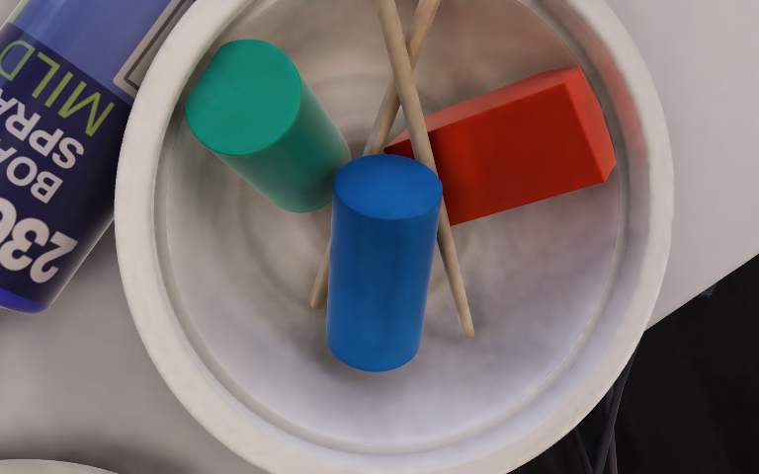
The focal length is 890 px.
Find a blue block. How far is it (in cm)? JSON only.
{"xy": [388, 260], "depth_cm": 23.6}
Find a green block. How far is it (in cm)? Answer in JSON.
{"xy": [253, 135], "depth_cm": 20.8}
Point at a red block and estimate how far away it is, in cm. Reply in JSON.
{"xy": [497, 149], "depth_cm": 24.6}
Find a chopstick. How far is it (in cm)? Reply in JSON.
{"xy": [411, 120], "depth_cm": 24.0}
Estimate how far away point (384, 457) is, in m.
0.24
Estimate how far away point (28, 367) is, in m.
0.26
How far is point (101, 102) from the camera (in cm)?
21.4
